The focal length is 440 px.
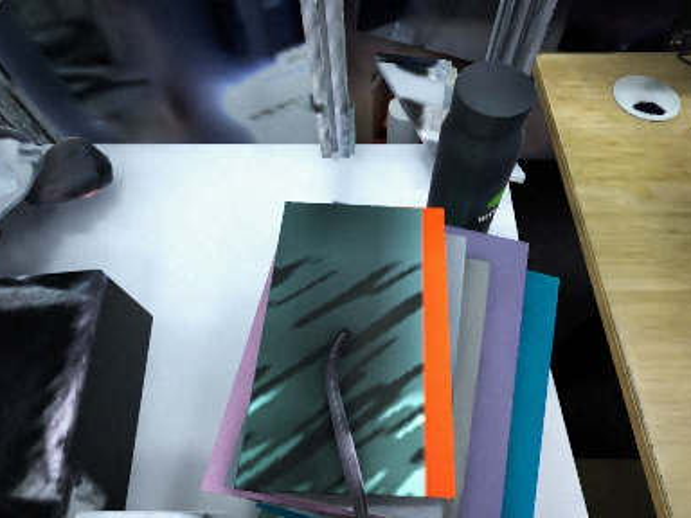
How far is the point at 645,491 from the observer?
835mm

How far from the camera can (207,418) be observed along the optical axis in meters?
0.464

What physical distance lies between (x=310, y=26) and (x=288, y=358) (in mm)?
338

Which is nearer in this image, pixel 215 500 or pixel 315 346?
pixel 315 346

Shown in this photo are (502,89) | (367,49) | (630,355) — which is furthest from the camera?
(367,49)

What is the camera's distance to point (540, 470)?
1.373 feet

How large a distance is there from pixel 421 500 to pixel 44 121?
699mm

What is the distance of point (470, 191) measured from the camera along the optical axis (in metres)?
0.420

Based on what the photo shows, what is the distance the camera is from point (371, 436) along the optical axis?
296 mm

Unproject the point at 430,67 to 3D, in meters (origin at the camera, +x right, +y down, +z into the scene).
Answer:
(0.125, -0.277, 0.632)

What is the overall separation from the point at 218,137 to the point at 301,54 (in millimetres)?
302

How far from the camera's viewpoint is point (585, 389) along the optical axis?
760 mm

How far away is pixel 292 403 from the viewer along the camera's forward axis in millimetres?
310

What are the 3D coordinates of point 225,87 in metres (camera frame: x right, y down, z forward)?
(-0.235, -0.343, 0.910)

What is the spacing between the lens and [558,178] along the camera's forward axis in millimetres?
1466

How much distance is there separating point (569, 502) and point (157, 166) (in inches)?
24.92

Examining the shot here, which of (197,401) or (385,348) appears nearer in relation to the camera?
(385,348)
